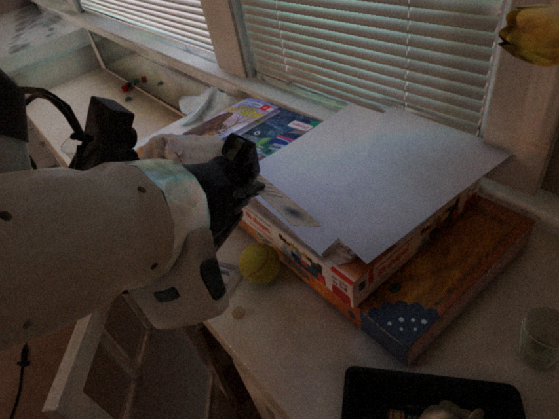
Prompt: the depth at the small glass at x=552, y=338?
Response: 46.4 cm.

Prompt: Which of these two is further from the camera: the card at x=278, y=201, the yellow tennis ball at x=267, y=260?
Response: The yellow tennis ball.

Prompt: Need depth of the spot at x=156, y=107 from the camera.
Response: 163.9 cm.

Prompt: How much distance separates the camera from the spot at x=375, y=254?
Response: 47.5 cm.

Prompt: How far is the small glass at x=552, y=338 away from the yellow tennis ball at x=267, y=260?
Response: 35.7 cm.

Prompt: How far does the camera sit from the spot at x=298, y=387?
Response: 49.4 cm.

